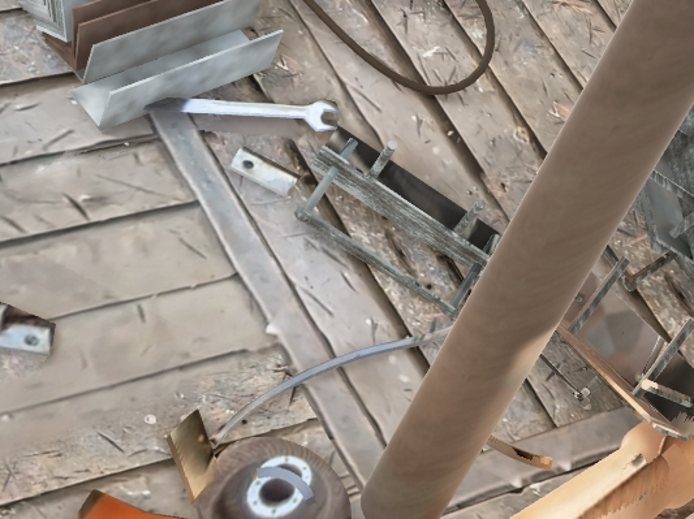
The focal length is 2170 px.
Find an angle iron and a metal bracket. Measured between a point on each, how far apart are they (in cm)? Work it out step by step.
Angle iron: at (146, 78), depth ≈ 178.7 cm
Metal bracket: at (361, 174), depth ≈ 173.7 cm
Gap across the image ≈ 19.6 cm
Depth gap = 178.7 − 173.7 = 5.0 cm
Straight-line distance = √(gap across the image² + depth gap²) = √(19.6² + 5.0²) = 20.2 cm
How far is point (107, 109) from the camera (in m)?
1.721
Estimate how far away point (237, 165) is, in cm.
175.8
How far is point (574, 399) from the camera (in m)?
1.715
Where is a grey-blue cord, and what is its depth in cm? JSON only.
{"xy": [238, 419], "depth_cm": 160.1}
